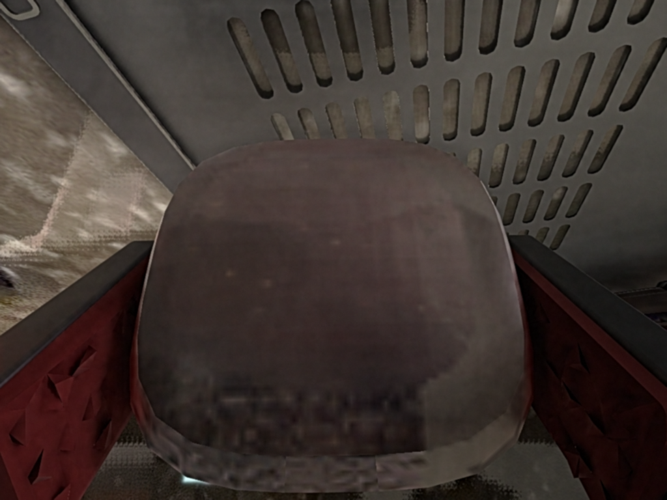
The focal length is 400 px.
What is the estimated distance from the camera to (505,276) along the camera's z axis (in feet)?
0.165

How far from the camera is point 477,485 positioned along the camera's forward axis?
0.975 feet

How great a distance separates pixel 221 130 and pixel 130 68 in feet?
0.078

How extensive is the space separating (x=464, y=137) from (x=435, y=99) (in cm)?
1.6

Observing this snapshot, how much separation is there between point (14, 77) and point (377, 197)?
0.091m

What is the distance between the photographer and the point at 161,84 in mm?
90

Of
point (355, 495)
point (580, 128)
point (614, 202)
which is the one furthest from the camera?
point (355, 495)

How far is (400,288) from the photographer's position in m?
0.048

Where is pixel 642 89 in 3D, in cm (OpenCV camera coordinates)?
(7.3, -3.8, 9.3)

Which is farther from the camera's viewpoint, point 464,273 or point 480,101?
point 480,101

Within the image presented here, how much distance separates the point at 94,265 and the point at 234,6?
136mm

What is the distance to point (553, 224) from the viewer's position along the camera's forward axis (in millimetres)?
143

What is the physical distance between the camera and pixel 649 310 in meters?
0.156

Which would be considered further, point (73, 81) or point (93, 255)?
point (93, 255)

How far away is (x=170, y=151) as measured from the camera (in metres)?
0.106

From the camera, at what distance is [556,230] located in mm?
146

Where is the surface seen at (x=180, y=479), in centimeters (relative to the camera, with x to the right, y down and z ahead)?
(-13.8, 20.7, 35.8)

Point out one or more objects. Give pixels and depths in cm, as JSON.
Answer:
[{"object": "dark grey side panel", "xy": [161, 60], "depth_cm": 8.5}]
